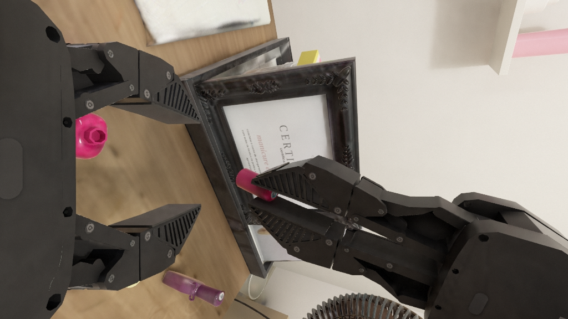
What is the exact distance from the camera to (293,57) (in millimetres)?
1036

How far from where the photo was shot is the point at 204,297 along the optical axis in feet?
0.953

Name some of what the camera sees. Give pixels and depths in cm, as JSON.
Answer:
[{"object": "purple polish bottle", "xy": [180, 281], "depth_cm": 30.1}, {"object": "black tray", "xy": [257, 55], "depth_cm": 40.6}]

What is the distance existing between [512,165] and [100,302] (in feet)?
4.025

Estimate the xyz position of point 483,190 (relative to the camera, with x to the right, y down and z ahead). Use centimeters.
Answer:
(81.2, 12.8, 98.5)

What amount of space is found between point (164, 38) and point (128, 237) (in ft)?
0.857

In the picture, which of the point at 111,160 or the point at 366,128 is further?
the point at 366,128

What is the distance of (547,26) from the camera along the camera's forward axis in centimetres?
68.0

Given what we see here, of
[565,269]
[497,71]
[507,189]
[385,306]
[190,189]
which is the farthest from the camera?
[507,189]

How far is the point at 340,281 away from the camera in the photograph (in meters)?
1.726

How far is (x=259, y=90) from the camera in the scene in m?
0.283

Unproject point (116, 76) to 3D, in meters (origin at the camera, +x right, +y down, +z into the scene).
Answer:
(-0.075, -0.037, 0.108)

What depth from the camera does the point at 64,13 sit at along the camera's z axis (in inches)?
8.23

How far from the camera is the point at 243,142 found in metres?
0.347

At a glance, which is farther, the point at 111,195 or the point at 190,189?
the point at 190,189

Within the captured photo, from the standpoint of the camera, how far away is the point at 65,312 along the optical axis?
225 mm

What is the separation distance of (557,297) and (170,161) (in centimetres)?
34.2

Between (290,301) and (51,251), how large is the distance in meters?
1.958
